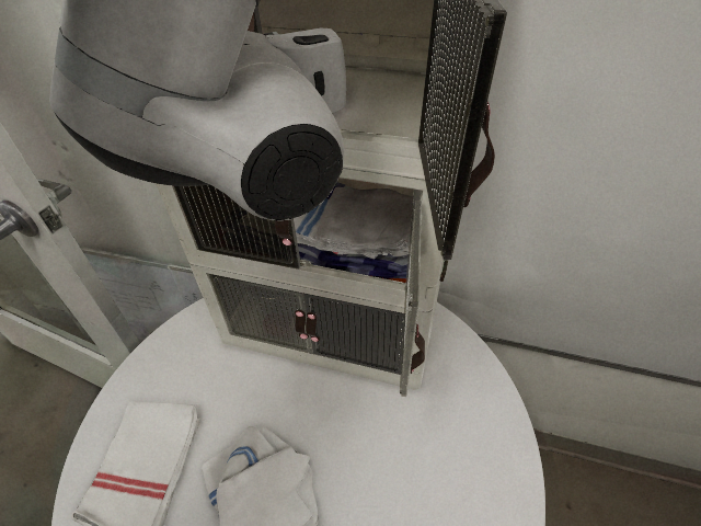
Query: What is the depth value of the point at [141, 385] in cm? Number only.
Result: 96.2
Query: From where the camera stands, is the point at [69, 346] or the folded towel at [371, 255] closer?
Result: folded towel at [371, 255]
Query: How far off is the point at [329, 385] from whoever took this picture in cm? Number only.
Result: 95.0
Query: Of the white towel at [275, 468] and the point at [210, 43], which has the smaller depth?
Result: point at [210, 43]
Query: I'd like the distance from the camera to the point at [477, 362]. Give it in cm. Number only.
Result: 97.9
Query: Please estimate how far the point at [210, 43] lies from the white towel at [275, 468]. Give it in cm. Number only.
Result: 74.1
